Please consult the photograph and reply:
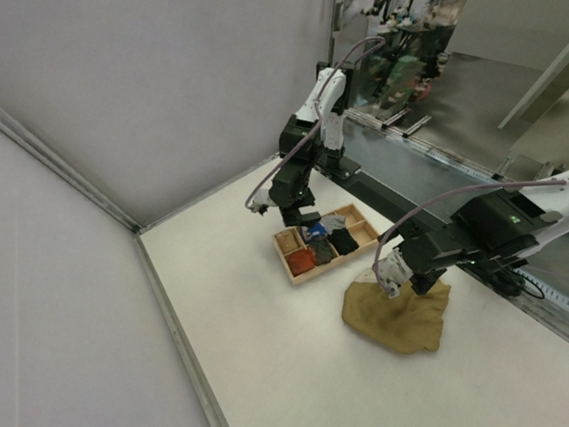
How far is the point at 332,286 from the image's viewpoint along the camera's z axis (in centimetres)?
59.3

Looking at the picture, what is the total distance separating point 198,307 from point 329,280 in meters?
0.387

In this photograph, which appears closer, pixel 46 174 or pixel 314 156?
pixel 314 156

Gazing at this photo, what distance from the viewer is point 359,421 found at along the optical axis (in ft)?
1.422

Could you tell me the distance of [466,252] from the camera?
0.277m

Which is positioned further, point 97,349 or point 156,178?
point 156,178

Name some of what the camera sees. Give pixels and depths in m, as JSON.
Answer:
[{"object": "wooden compartment box", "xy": [358, 220], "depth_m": 0.697}, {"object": "beige rolled underwear", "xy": [287, 243], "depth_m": 0.628}, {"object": "black rolled underwear", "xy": [346, 247], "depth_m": 0.575}, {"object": "dark grey rolled underwear", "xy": [321, 252], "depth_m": 0.588}, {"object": "rust-red folded underwear", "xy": [301, 260], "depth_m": 0.585}]

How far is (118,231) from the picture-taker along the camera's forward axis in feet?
2.309

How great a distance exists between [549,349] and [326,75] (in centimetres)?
85.2

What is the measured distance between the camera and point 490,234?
0.260 metres

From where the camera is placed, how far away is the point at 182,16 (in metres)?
0.513

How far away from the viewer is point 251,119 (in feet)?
2.731

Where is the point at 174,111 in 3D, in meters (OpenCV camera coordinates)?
(-0.347, -0.331, 0.643)

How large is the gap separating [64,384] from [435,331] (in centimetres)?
68.4

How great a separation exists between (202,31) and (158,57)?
14.7 cm

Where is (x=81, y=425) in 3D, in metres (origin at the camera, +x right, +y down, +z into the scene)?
(-0.233, 0.244, 0.257)

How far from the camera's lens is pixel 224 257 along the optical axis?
2.208ft

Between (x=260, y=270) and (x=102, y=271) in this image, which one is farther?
(x=260, y=270)
